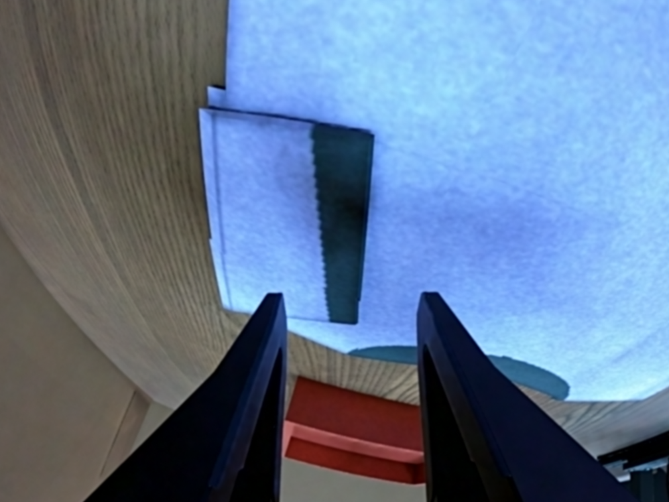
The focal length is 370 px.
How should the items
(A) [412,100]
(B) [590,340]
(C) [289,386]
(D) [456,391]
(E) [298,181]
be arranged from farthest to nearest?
(C) [289,386], (B) [590,340], (E) [298,181], (A) [412,100], (D) [456,391]

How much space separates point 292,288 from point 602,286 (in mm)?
135

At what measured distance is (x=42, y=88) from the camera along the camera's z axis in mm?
115

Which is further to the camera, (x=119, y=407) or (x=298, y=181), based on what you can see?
(x=119, y=407)

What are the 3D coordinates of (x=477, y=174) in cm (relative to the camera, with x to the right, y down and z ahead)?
(4.2, -2.2, 10.1)

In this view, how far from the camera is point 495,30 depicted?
0.224 feet

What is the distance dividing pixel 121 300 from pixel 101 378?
1.071ft

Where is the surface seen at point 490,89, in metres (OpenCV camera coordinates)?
(0.039, -0.040, 0.080)

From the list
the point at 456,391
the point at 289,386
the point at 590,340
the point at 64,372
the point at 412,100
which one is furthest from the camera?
the point at 64,372

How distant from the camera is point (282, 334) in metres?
0.095

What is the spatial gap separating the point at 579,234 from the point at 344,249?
85mm

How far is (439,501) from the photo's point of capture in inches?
2.95

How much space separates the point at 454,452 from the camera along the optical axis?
8.0 cm

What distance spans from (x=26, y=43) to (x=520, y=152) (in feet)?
0.629

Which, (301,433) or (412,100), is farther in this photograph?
(301,433)

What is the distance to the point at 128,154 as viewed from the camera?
0.446 ft

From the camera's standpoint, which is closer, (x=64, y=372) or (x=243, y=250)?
(x=243, y=250)

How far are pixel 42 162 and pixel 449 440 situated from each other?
0.746ft

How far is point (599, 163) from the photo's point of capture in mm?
85

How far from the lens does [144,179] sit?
14.5 centimetres

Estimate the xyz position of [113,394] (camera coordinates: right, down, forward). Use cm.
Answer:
(-37.9, 24.7, 51.9)

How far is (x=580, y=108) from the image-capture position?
2.97 inches
